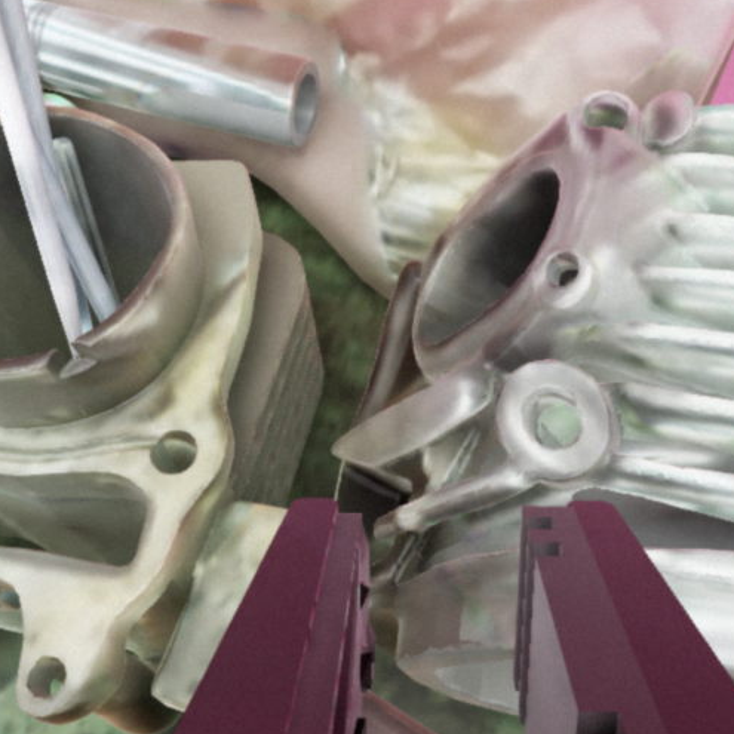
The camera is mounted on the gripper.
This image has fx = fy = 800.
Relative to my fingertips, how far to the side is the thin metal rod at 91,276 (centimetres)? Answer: Left by 7.7 cm
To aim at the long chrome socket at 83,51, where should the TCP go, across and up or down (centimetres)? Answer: Left by 9.8 cm / up by 5.9 cm
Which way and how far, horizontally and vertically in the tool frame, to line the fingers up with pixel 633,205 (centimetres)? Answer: Right by 3.1 cm / up by 2.5 cm
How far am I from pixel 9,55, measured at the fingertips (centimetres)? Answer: ~14.1 cm
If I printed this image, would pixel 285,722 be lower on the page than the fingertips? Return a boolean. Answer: True
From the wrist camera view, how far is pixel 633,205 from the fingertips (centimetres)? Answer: ~8.6 cm
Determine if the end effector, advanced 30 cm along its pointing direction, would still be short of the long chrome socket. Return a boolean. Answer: False
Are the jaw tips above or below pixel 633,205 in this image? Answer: Below
